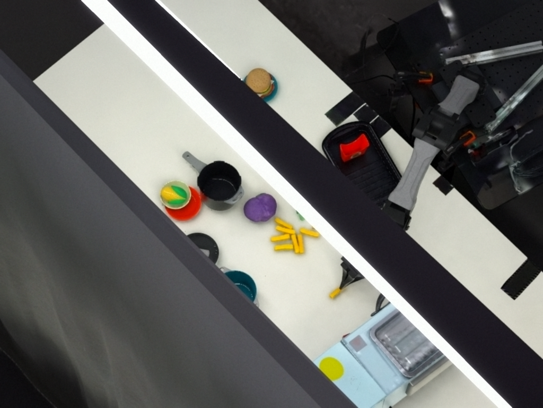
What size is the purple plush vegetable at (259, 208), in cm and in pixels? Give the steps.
True size ≈ 8.9 cm
Opposite edges: (245, 216), (275, 201)
Apparent size = √((275 - 245)² + (216 - 201)²) = 34 px
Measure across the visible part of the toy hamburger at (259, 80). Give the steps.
True size ≈ 6.5 cm
Opposite edges: (250, 71), (267, 88)
Apparent size = √((267 - 250)² + (88 - 71)²) = 24 px
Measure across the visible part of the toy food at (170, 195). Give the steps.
True size ≈ 6.9 cm
Opposite edges: (161, 195), (187, 195)
Apparent size = 187 - 161 = 26 px
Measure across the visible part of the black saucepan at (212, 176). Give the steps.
True size ≈ 11.1 cm
Opposite edges: (197, 184), (234, 167)
Apparent size = √((234 - 197)² + (184 - 167)²) = 41 px
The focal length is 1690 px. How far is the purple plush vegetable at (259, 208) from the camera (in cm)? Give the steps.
Distance from the camera = focal length · true size / apparent size = 1690 · 8.9 / 34 = 442.4 cm
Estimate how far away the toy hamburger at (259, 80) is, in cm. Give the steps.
Distance from the camera = focal length · true size / apparent size = 1690 · 6.5 / 24 = 457.7 cm
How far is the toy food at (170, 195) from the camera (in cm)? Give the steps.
Distance from the camera = focal length · true size / apparent size = 1690 · 6.9 / 26 = 448.5 cm
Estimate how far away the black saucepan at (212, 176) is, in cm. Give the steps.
Distance from the camera = focal length · true size / apparent size = 1690 · 11.1 / 41 = 457.5 cm
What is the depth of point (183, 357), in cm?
283.2
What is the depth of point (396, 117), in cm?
547.3
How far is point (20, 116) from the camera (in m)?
2.576
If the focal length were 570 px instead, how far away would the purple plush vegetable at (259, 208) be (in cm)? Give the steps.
Distance from the camera = focal length · true size / apparent size = 570 · 8.9 / 34 = 149.2 cm
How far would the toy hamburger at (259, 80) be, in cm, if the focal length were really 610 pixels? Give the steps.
Distance from the camera = focal length · true size / apparent size = 610 · 6.5 / 24 = 165.2 cm
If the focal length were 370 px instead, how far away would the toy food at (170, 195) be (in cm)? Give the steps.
Distance from the camera = focal length · true size / apparent size = 370 · 6.9 / 26 = 98.2 cm
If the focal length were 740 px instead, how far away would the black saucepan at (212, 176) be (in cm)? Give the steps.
Distance from the camera = focal length · true size / apparent size = 740 · 11.1 / 41 = 200.3 cm
